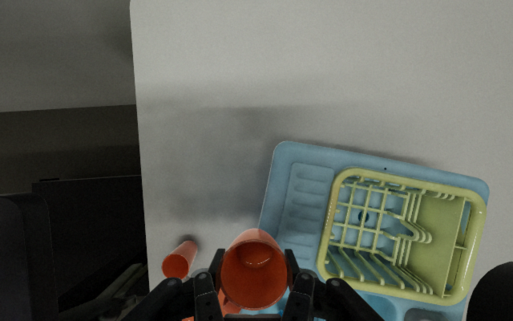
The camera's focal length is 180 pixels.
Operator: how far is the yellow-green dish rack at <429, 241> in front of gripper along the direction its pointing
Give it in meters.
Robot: Approx. 0.056 meters.
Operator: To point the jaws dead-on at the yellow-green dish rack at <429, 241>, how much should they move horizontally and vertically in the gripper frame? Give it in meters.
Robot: It's 0.221 meters right and 0.013 meters down.
